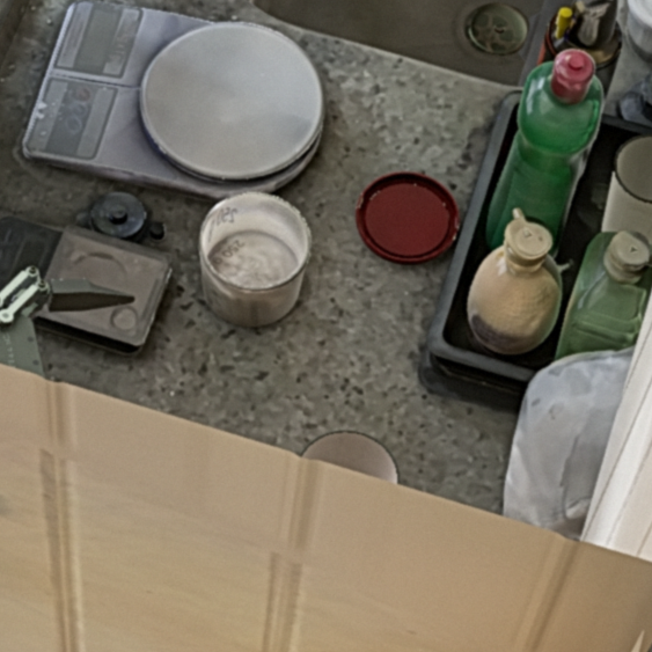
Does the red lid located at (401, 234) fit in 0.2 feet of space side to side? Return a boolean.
False
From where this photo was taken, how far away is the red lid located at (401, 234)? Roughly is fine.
About 6 feet.
